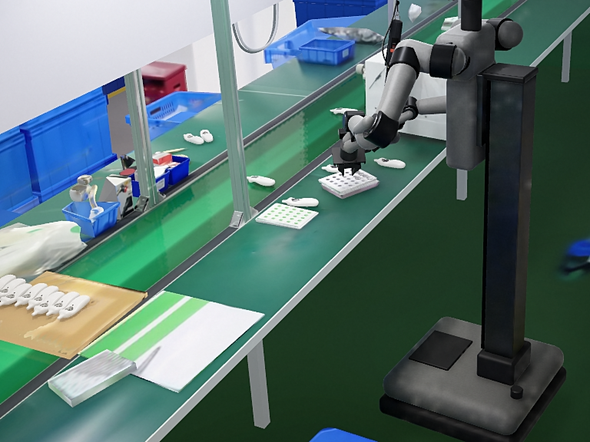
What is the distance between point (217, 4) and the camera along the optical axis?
267.8 centimetres

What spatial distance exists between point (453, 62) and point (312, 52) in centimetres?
184.9

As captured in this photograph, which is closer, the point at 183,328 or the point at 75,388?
the point at 75,388

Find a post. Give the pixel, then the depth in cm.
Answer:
(227, 55), 273.2 cm

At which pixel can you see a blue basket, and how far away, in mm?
(328, 52), 4349 mm

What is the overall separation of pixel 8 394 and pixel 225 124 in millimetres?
1023

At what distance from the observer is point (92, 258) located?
9.313ft

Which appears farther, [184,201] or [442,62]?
[184,201]

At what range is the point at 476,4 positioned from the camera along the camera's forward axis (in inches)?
106.34

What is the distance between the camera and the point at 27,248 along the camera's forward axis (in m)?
2.760

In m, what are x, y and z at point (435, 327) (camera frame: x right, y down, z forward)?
(0.507, 0.383, 3.443)

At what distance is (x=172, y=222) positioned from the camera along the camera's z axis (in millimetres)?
3026

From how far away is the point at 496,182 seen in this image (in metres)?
2.855

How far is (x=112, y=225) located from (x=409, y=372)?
1094mm

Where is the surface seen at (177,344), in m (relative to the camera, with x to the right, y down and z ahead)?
(-0.290, 0.305, 2.366)

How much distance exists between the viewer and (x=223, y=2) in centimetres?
267.4

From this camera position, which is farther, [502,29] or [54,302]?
[502,29]

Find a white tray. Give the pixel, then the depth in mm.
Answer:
(348, 184), 3110 mm

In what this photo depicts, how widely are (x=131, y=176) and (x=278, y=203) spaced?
529 millimetres

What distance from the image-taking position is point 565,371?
10.864 ft
